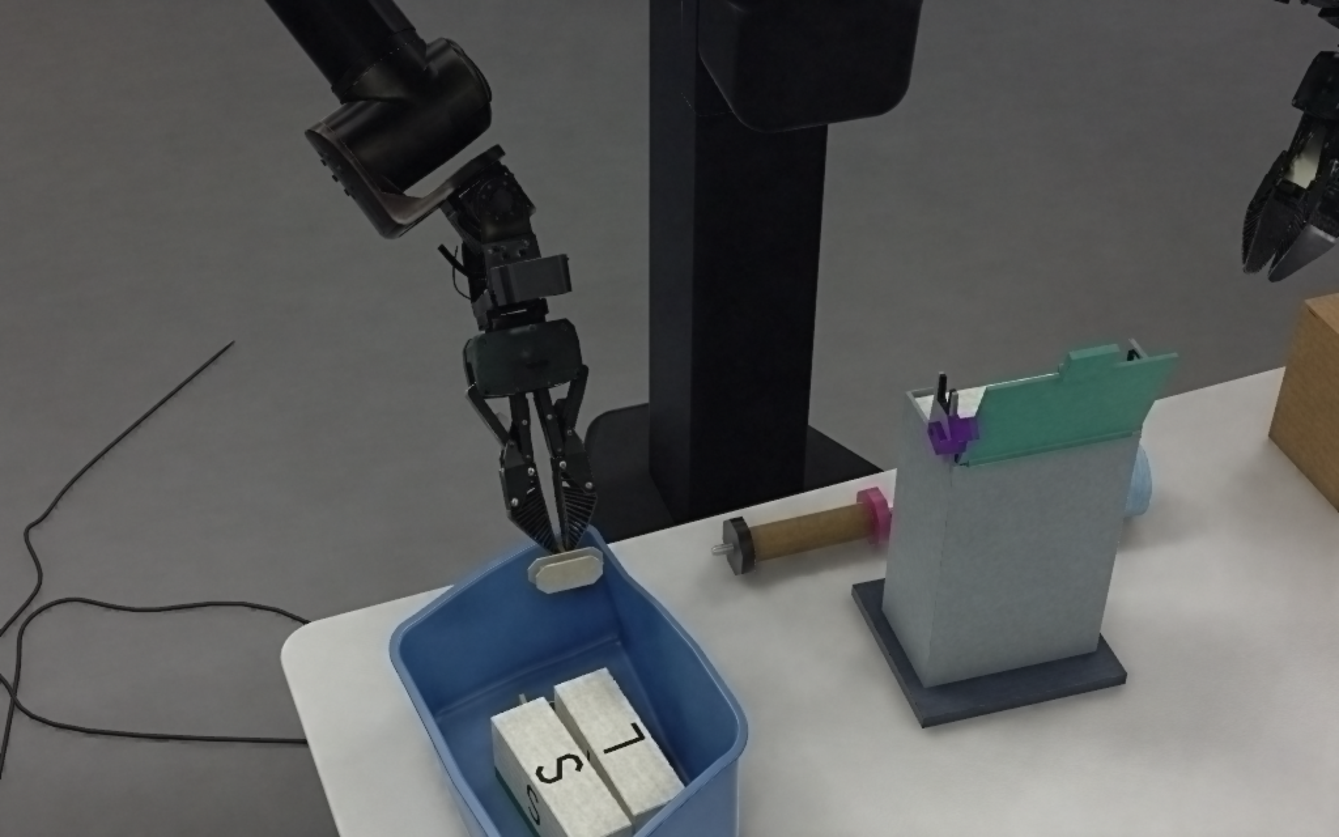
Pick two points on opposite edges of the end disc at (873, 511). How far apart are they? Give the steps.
True span ~ 4.8 cm
Edge pixels: (868, 489), (882, 542)
Apparent span = sqrt((882 - 868)**2 + (542 - 489)**2) = 55 px
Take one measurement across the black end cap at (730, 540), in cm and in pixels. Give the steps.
True span ~ 4.8 cm
Edge pixels: (726, 520), (738, 575)
Apparent span = sqrt((738 - 726)**2 + (575 - 520)**2) = 56 px
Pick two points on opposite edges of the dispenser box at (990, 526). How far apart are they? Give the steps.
True span ~ 17.6 cm
Edge pixels: (892, 511), (1117, 547)
Apparent span = sqrt((1117 - 892)**2 + (547 - 511)**2) = 228 px
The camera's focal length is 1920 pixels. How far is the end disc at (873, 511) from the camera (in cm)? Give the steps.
Distance from the camera = focal length * true span / apparent span = 1920 * 4.8 / 55 = 167.6 cm
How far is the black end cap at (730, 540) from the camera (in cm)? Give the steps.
Distance from the camera = focal length * true span / apparent span = 1920 * 4.8 / 56 = 164.6 cm
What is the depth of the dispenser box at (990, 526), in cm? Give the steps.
Distance from the camera = focal length * true span / apparent span = 1920 * 17.6 / 228 = 148.2 cm
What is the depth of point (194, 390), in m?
3.097
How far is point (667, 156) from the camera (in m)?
2.116
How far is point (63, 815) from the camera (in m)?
2.417
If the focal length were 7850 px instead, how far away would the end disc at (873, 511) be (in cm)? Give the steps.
Distance from the camera = focal length * true span / apparent span = 7850 * 4.8 / 55 = 685.1 cm
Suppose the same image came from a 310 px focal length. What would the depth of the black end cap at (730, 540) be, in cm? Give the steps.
Distance from the camera = focal length * true span / apparent span = 310 * 4.8 / 56 = 26.6 cm
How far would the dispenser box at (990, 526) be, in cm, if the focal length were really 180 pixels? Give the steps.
Distance from the camera = focal length * true span / apparent span = 180 * 17.6 / 228 = 13.9 cm
